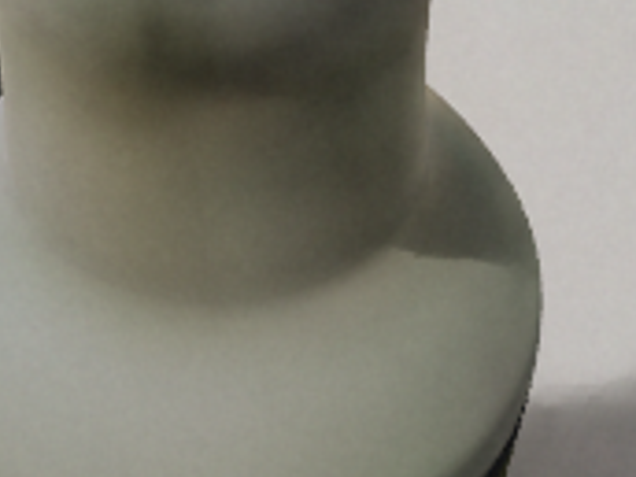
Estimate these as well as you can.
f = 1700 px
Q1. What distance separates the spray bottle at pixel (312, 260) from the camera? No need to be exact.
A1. It's roughly 0.15 m from the lens.

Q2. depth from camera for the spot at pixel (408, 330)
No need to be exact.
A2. The camera is 0.16 m from the spot at pixel (408, 330).

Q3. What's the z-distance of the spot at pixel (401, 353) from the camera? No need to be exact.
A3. That's 0.16 m.

